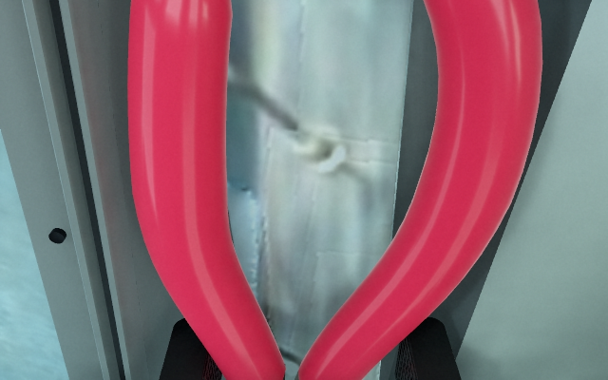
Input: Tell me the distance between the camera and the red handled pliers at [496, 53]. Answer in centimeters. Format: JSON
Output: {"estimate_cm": 5.6}
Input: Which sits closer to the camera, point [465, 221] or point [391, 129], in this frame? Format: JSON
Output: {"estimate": "point [465, 221]"}
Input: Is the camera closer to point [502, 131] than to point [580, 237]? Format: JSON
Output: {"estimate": true}
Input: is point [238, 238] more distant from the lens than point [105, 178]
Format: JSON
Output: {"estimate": true}
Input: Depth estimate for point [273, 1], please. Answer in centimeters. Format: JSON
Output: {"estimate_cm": 7.7}
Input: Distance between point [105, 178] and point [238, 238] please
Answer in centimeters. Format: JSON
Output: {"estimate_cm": 3.8}
